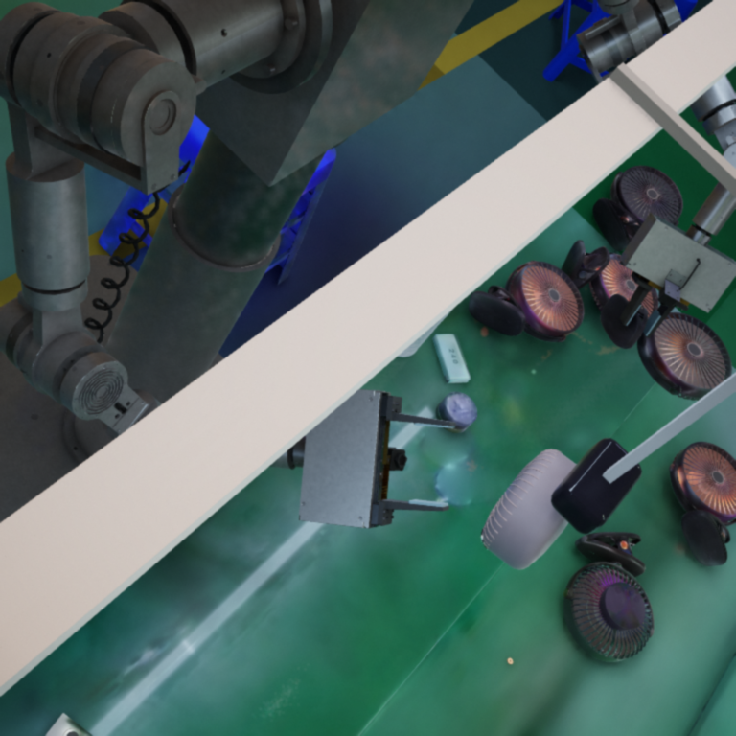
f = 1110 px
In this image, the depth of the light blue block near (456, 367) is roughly 1.89 meters.
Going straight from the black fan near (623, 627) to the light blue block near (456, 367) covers 0.50 meters.
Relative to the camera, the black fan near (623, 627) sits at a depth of 1.70 meters.
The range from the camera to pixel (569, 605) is 1.73 meters.
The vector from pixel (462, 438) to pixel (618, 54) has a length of 0.65 meters.
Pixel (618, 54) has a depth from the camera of 1.59 meters.
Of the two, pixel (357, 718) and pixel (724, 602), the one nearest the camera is pixel (357, 718).
